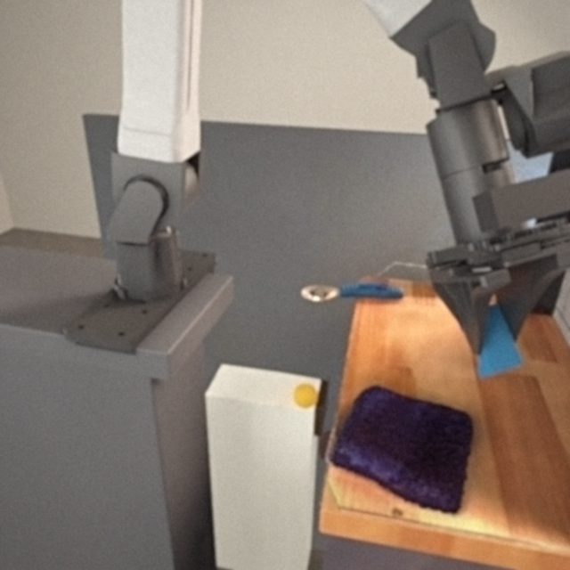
### Guess how far the blue toy near (499, 354) is from the lens.
44.6 cm.

### Is it the case that the point at (460, 430) lies farther from the camera than the spoon near (367, 288)? Return a boolean.
False

### I'm trying to tell which is farther from the camera, the folded purple cloth near (413, 432) or the point at (365, 69).
The point at (365, 69).

### Camera distance of the point at (149, 411)?
49.8 cm.

### Estimate how far the point at (460, 430) lies from the point at (530, 22) in the physical scene.
200.8 cm.

